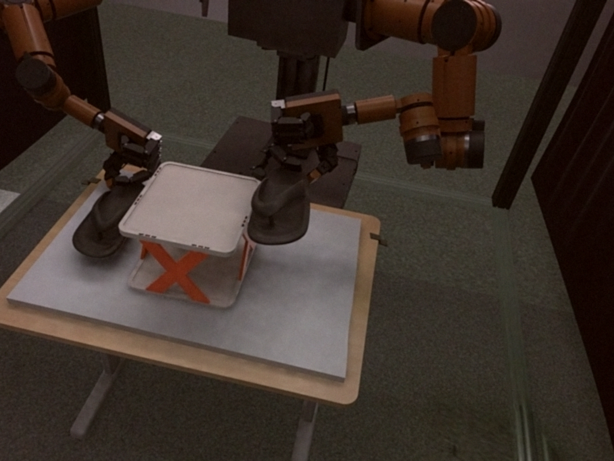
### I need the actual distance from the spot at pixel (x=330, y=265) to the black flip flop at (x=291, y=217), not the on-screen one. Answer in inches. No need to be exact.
12 inches

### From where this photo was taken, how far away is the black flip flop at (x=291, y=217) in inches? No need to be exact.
41 inches

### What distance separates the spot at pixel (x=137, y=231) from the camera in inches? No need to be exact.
42 inches

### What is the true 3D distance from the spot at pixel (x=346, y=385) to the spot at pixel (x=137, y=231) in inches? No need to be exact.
20 inches

